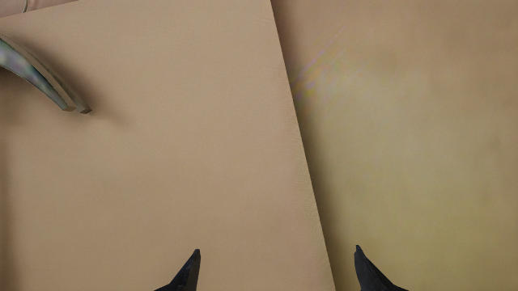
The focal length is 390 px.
Up or down in the image to point at the spot at 122,6? Answer in a sentence. In this camera frame, the fingers aim at the spot at 122,6 once they move up.
Horizontally speaking, is the spot at 169,70 right of the tool tip? True or false? false
how far left or right do the fingers have to go to be in line with the spot at 251,68
Answer in a sentence. To be in line with the spot at 251,68, the fingertips should slide 1.2 cm left.
Is the gripper to the left of the spot at 122,6 in the image? True or false? false
In camera terms, does the TCP go up or down to point at the spot at 169,70? Answer in a sentence. In image space, the end effector points at the spot at 169,70 after moving up.
please estimate depth for the spot at 251,68
Answer in a sentence. The depth at the spot at 251,68 is 22.2 cm.
